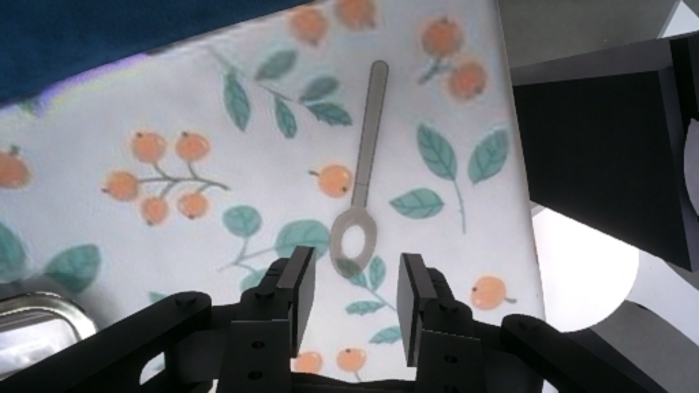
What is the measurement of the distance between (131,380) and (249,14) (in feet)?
0.68

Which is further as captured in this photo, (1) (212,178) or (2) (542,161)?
(2) (542,161)

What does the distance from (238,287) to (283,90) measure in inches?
4.90

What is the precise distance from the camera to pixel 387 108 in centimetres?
25.3

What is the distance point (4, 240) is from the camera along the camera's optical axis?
25.4 cm

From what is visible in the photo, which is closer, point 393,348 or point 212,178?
point 212,178

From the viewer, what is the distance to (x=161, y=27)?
0.24 m

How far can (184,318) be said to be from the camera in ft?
0.32

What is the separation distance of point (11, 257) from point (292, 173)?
6.90 inches

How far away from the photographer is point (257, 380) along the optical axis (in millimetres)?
72

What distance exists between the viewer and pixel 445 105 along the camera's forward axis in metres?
0.26

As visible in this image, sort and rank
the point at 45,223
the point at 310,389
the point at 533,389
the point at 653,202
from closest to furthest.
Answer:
the point at 310,389, the point at 533,389, the point at 45,223, the point at 653,202

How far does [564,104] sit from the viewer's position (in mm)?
374

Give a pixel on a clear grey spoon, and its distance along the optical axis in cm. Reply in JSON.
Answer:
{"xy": [359, 208], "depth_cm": 25.9}

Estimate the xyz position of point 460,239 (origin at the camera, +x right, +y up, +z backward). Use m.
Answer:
(0.071, -0.027, -0.272)

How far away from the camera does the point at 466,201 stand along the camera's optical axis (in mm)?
267

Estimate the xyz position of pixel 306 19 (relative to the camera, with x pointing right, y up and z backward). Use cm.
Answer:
(-2.4, 9.9, -24.0)

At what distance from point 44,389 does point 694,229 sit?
1.159 feet
